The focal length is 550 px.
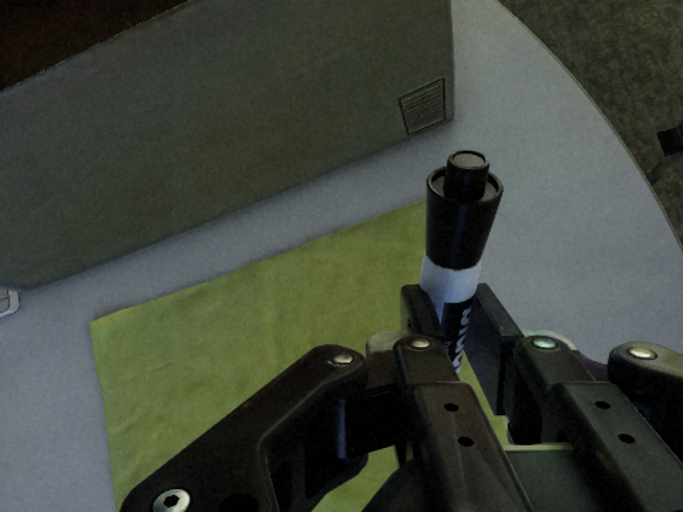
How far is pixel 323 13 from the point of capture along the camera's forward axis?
0.31 meters

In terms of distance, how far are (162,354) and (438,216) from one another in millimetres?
442

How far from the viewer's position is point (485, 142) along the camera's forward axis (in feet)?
1.62

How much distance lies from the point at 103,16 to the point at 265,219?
306 mm

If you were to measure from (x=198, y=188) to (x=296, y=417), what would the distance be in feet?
1.32

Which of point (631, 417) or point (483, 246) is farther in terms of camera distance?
point (483, 246)

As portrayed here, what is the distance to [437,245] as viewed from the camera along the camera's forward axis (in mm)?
144

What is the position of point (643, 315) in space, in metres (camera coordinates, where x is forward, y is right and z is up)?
(0.442, 0.240, -0.047)

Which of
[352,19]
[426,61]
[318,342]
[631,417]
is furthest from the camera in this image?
[318,342]

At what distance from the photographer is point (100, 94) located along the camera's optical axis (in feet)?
1.04

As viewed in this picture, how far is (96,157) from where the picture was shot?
0.38 meters

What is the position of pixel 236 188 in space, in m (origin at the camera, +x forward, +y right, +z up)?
(0.494, -0.094, 0.061)

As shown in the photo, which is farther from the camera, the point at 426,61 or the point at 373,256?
the point at 373,256

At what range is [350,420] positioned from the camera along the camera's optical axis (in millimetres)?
114

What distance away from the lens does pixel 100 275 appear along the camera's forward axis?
556 mm

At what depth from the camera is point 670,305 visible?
0.44 metres

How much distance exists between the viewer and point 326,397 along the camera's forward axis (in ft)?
0.35

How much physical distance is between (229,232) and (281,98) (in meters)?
0.18

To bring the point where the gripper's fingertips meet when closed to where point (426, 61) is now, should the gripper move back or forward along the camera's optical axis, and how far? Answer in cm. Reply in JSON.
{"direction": "forward", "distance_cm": 22.0}

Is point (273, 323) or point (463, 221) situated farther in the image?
point (273, 323)

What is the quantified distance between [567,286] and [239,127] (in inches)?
11.47

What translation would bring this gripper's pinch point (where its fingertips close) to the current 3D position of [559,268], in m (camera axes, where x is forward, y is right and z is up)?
(0.293, 0.151, 0.007)

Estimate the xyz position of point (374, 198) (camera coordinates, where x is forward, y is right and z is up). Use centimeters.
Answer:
(50.8, 3.1, 5.3)

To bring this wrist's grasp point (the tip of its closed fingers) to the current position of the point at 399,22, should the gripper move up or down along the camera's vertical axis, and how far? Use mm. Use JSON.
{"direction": "up", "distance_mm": 160}

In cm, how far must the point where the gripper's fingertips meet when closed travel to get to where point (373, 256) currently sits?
32.6

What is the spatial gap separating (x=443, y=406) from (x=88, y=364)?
52.6 cm

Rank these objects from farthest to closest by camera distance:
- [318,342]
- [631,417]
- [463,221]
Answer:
[318,342]
[463,221]
[631,417]
